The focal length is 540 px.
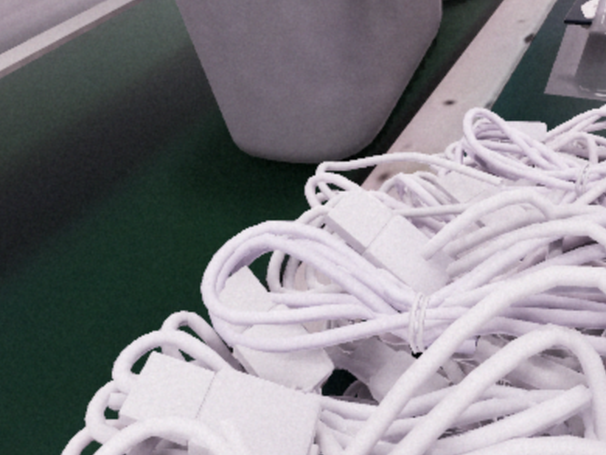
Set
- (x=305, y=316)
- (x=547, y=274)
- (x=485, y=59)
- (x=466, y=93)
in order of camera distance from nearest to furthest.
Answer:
(x=547, y=274) → (x=305, y=316) → (x=466, y=93) → (x=485, y=59)

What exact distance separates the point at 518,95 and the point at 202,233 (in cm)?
19.0

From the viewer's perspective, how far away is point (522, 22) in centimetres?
35.5

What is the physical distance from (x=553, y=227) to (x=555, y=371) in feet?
0.090

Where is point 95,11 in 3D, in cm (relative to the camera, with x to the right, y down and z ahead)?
(-22.2, -23.3, 57.3)

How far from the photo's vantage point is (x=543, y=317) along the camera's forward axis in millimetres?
103

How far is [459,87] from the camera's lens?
31.3 cm

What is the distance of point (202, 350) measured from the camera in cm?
11.4

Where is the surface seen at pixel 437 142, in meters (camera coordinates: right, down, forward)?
(0.071, -0.046, 0.280)

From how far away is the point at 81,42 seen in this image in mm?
517

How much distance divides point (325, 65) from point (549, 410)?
0.636 feet

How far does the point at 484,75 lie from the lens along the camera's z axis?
12.48 inches

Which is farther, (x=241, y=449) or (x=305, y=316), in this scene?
(x=305, y=316)

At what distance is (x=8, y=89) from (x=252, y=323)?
0.441 meters

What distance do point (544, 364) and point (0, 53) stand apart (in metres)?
0.582

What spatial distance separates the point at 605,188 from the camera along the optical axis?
0.160 meters

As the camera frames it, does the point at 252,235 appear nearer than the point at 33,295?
Yes

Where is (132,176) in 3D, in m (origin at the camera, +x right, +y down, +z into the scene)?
(-0.099, -0.032, 0.326)

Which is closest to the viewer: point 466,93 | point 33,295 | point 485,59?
point 33,295

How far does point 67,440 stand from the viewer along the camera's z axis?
21.1 centimetres

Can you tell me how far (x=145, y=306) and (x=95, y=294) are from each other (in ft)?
0.095

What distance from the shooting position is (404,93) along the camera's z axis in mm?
327

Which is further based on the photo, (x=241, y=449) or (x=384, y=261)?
(x=384, y=261)
